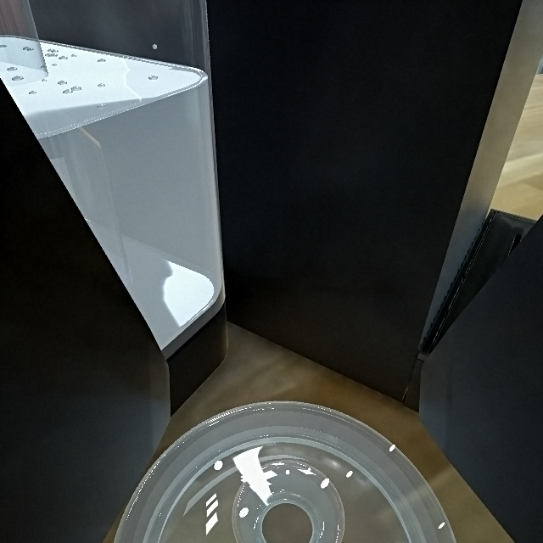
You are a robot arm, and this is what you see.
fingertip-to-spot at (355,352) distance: 0.080 m
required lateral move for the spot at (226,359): Left
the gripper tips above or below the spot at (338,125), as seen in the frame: Below
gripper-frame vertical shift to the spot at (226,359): Down: 0.026 m
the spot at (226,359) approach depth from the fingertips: 0.094 m
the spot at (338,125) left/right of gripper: Right
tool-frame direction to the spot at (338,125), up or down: Up
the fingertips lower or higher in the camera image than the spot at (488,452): Higher
